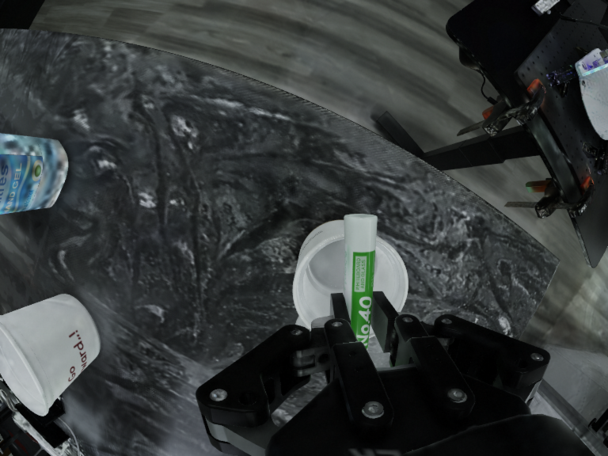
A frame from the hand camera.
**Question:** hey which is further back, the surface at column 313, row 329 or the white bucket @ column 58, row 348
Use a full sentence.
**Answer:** Between the white bucket @ column 58, row 348 and the surface at column 313, row 329, the one that lies farther from the camera is the white bucket @ column 58, row 348.

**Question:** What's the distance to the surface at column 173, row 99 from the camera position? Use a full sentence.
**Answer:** Looking through the camera, the surface at column 173, row 99 is about 28.8 cm away.

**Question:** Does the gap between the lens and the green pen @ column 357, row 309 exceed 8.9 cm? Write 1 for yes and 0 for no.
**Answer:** 1

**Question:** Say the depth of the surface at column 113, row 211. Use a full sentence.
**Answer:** The surface at column 113, row 211 is at a depth of 31.1 cm.

